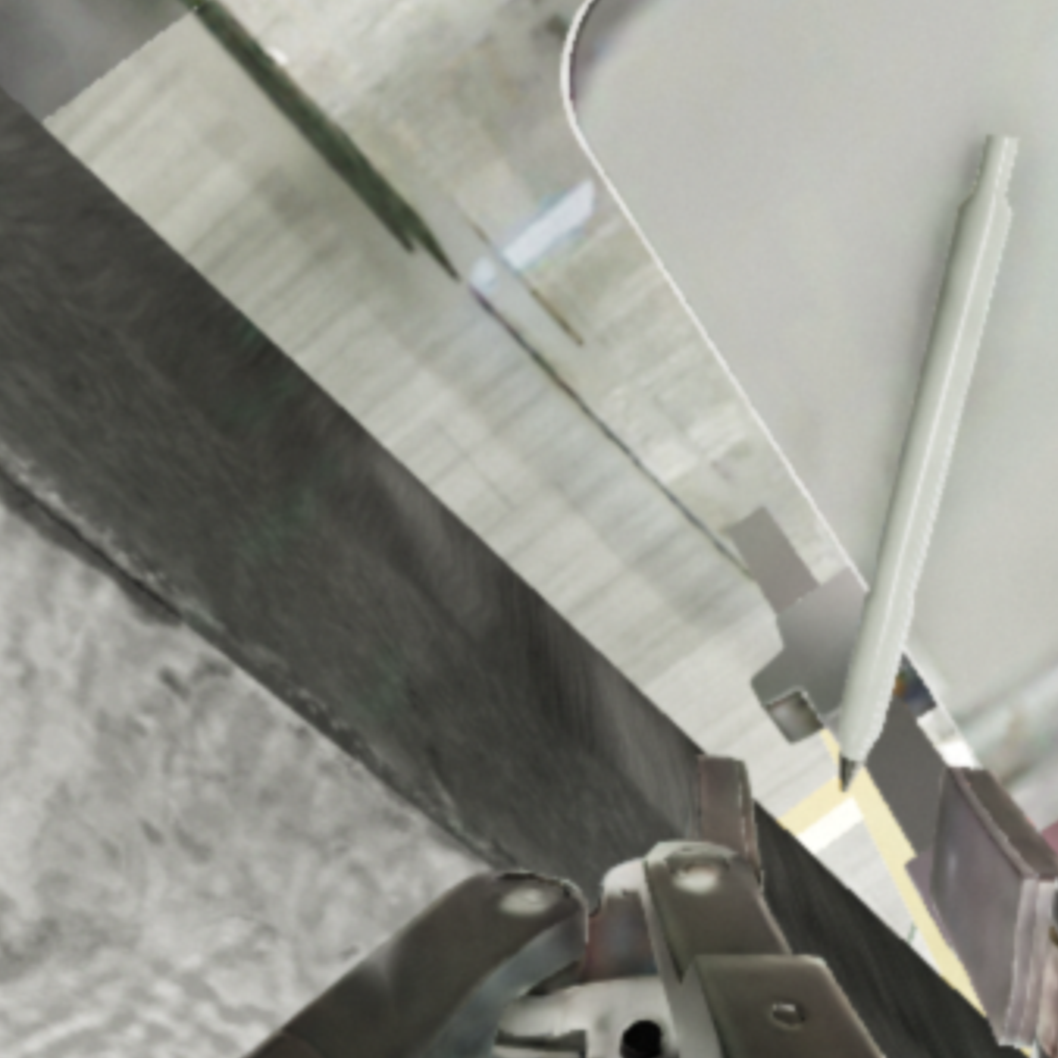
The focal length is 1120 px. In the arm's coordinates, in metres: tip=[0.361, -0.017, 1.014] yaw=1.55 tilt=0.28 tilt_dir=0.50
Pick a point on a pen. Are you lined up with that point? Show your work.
Pen: at (931, 430)
Going straight down, the gripper lands at: (536, 180)
Offset right in the image ≈ 0.039 m
Offset up in the image ≈ 0.038 m (measured in the arm's xy plane; from this camera angle, the point appears below the landing spot)
Image right, in the arm's axes = (cos(yaw), sin(yaw)) = (cos(1.55), sin(1.55)) = (0.021, 1.000)
Image up, in the arm's axes = (-sin(yaw), cos(yaw)) = (-1.000, 0.021)
Move = offset right · image right + offset up · image up = 0.039 · (0.021, 1.000) + 0.038 · (-1.000, 0.021) = (-0.037, 0.040) m
Target = tip + move = (0.361, -0.017) + (-0.037, 0.040) = (0.324, 0.023) m
Length of the move = √((-0.037)² + 0.040²) = 0.054 m
Lined up (within 0.02 m)? 0.054 ≥ 0.02, so no
